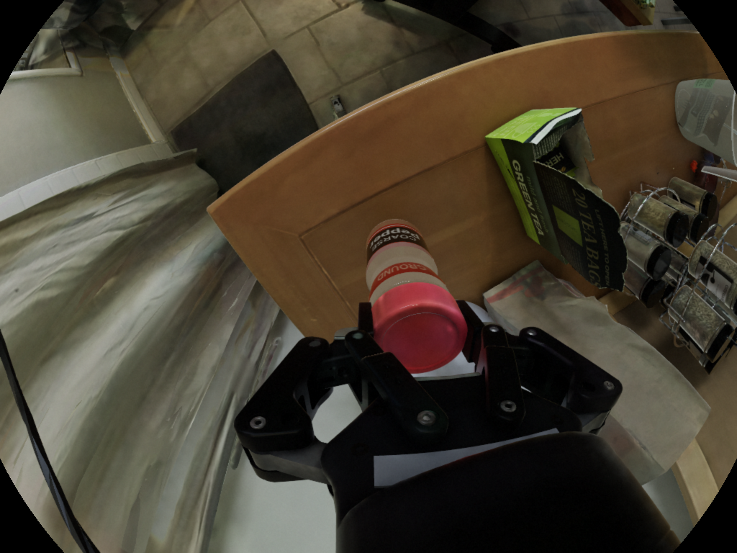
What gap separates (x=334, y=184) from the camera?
0.277m

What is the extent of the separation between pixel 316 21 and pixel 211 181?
0.772 m

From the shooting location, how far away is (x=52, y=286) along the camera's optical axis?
30.5cm

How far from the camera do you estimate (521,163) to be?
0.691 ft

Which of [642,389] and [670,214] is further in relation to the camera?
[670,214]

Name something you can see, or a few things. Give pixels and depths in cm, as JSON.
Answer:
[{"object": "green black box", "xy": [562, 213], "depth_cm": 18.3}, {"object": "wire spice rack", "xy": [676, 288], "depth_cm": 18.1}, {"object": "spice jar", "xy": [663, 225], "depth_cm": 20.4}]

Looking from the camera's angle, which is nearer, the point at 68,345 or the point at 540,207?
the point at 540,207

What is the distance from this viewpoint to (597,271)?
0.167m

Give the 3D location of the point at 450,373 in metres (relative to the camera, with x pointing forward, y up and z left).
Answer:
(0.241, -0.088, -0.075)

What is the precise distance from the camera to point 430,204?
290 mm

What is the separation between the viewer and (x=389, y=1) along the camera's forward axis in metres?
0.733

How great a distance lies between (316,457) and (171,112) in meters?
1.447

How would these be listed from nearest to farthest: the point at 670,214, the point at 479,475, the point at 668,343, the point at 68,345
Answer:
the point at 479,475 < the point at 670,214 < the point at 668,343 < the point at 68,345

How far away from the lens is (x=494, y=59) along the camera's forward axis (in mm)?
207

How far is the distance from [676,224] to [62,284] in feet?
3.236

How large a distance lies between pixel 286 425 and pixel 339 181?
0.248m

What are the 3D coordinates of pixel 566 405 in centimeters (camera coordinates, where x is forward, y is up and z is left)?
(8.0, -4.8, -7.4)

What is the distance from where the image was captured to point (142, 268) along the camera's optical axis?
1.955 feet
